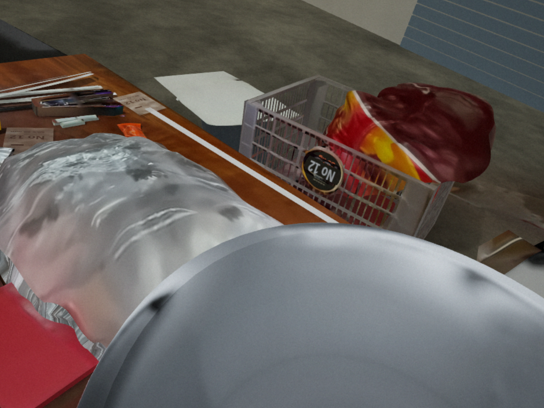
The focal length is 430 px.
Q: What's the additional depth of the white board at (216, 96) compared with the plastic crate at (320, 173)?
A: The white board at (216, 96) sits 0.278 m further back.
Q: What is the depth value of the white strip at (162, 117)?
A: About 0.621 m from the camera.
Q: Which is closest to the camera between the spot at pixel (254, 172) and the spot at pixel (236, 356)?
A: Should be the spot at pixel (236, 356).
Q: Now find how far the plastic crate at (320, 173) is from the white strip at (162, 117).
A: About 0.377 m.
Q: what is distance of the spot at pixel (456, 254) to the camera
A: The depth is 0.319 m.
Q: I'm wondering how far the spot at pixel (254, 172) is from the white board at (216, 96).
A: ~0.668 m
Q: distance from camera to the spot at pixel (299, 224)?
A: The spot at pixel (299, 224) sits about 0.307 m away.
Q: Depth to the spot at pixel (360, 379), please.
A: The depth is 0.330 m.
